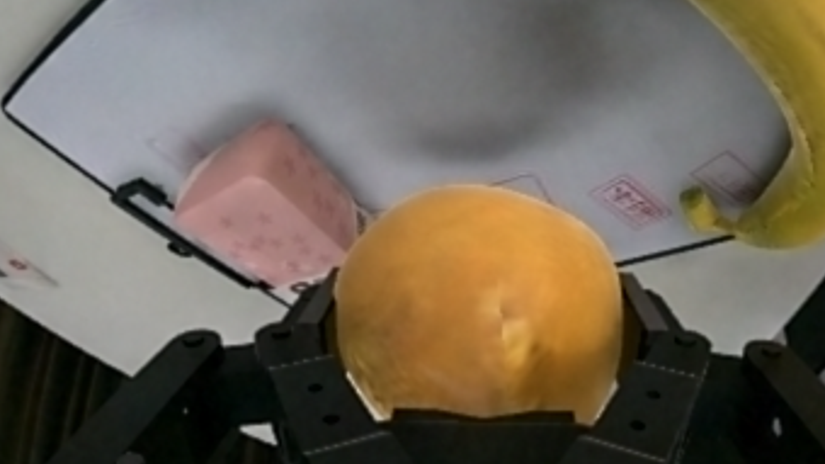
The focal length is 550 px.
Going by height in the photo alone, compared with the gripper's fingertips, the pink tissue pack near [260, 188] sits higher.
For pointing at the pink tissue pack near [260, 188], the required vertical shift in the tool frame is up.
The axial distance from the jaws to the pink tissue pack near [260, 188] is 11 mm.
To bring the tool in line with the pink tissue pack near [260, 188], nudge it left.
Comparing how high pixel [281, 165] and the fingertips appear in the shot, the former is higher.
